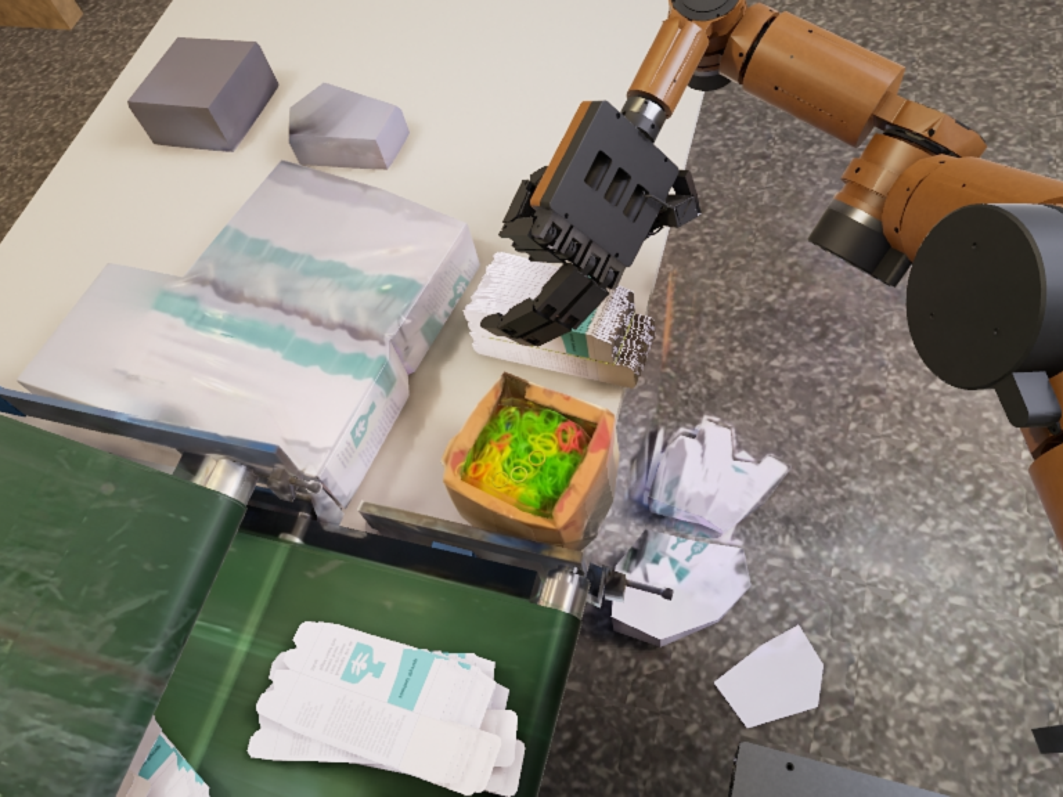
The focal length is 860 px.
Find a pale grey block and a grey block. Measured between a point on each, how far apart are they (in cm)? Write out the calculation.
Pale grey block: pixel (320, 115), depth ≈ 131.1 cm
Grey block: pixel (215, 82), depth ≈ 134.3 cm
Difference across the image ≈ 18.2 cm
Depth difference = 134.3 - 131.1 = 3.2 cm
Distance = √(difference across the image² + depth difference²) = √(18.2² + 3.2²) = 18.5 cm
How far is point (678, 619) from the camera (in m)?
1.48
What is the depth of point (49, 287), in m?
1.30
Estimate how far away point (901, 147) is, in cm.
82.1
